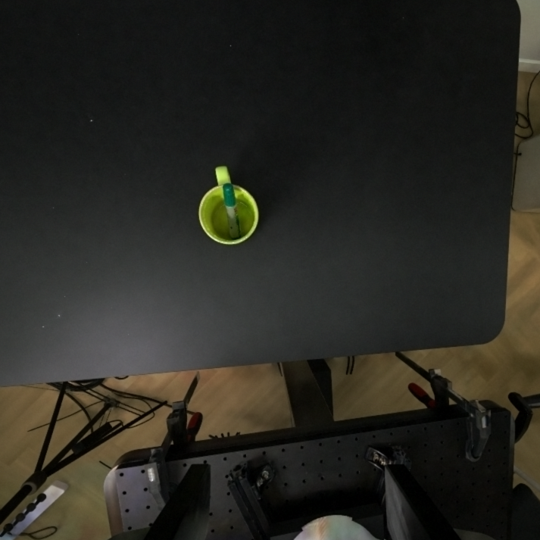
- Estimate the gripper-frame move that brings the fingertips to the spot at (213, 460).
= 4.8 inches left, 6.4 inches down, 13.4 inches forward
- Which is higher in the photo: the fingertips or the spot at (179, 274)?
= The spot at (179, 274)
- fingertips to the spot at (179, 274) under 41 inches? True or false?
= True
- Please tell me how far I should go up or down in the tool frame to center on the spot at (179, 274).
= 5.1 inches up
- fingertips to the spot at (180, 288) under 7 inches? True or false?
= False
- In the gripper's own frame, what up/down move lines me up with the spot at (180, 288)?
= 4.1 inches up
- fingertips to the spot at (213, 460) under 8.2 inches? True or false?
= False
